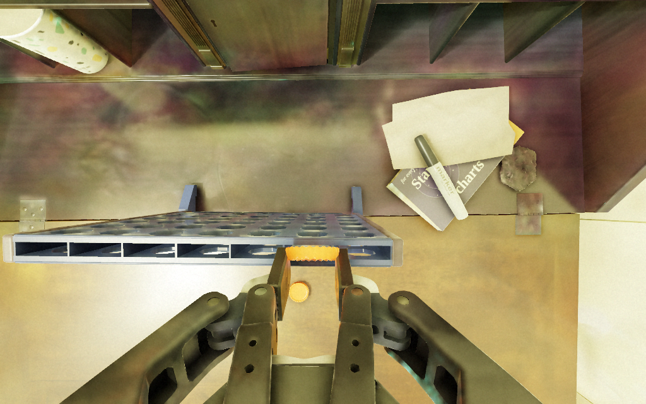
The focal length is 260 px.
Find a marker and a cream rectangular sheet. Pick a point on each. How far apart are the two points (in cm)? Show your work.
Marker: pixel (450, 200), depth ≈ 37.2 cm
Cream rectangular sheet: pixel (477, 131), depth ≈ 38.5 cm
Difference across the image ≈ 11.2 cm
Depth difference = 38.5 - 37.2 = 1.3 cm
Straight-line distance = √(difference across the image² + depth difference²) = √(11.2² + 1.3²) = 11.3 cm
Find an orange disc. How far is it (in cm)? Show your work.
Position in the image: (295, 252)
Opposite edges: (286, 253), (338, 253)
Size in the image = 338 - 286 = 52 px
Physical size ≈ 3.0 cm
Distance = focal length × physical size / size in the image = 260 × 3.0 / 52 = 15.0 cm
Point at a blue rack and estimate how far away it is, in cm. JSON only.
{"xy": [313, 229], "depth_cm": 23.2}
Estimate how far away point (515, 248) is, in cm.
41.8
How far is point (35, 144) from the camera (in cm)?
41.7
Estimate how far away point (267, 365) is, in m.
0.077
